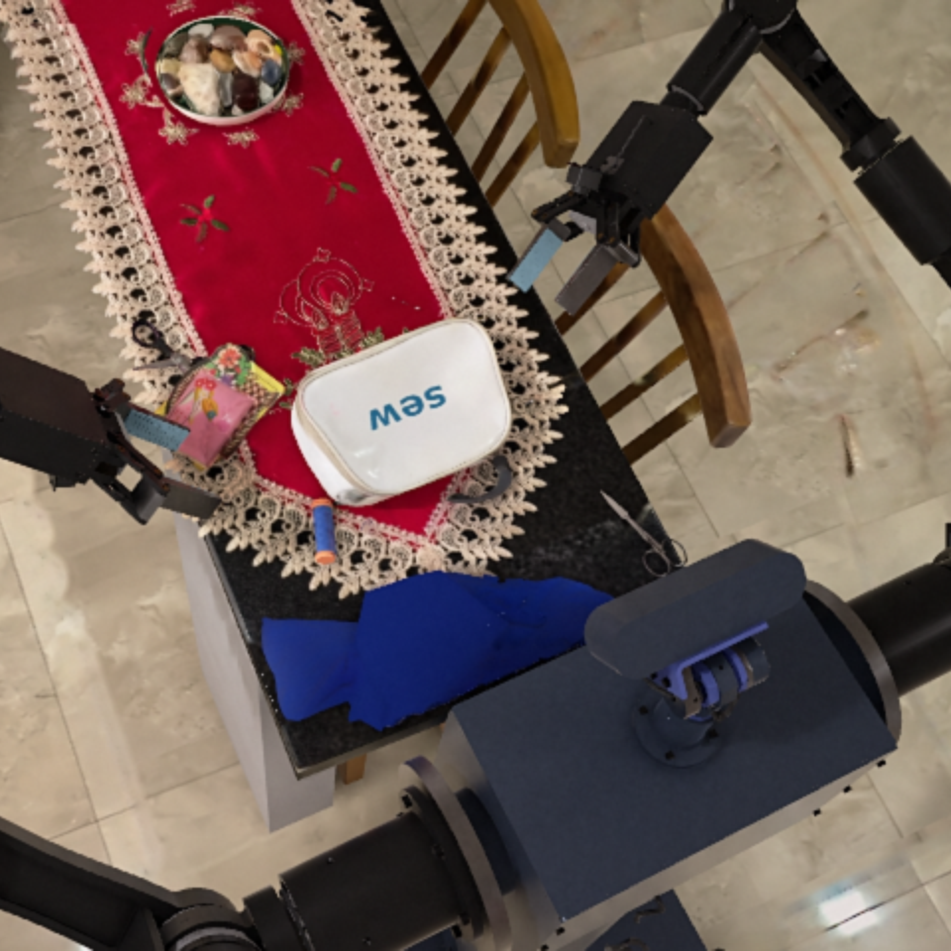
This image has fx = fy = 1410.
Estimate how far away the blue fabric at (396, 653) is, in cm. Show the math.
Real size ≈ 31.0 cm
Endpoints: (276, 687), (605, 594)
Size in the image = √((605 − 276)² + (687 − 594)²) = 342 px
Distance = focal length × real size / size in the image = 1410 × 31.0 / 342 = 127.8 cm
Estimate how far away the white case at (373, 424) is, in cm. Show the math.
Real size ≈ 19.9 cm
Endpoints: (301, 452), (501, 375)
Size in the image = √((501 − 301)² + (452 − 375)²) = 214 px
Distance = focal length × real size / size in the image = 1410 × 19.9 / 214 = 131.1 cm
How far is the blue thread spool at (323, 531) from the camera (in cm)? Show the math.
Real size ≈ 6.1 cm
Endpoints: (321, 499), (326, 564)
Size in the image = √((326 − 321)² + (564 − 499)²) = 65 px
Distance = focal length × real size / size in the image = 1410 × 6.1 / 65 = 132.3 cm
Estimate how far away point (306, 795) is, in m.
2.140
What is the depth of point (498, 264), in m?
1.455
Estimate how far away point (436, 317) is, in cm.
141.7
